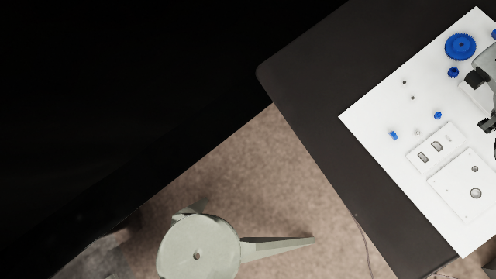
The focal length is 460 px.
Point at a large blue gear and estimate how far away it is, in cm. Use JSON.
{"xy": [460, 44], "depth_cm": 97.9}
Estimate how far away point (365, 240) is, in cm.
167.9
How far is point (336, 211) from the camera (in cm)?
173.6
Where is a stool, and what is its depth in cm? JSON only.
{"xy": [220, 251], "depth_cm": 135.7}
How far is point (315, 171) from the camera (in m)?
1.79
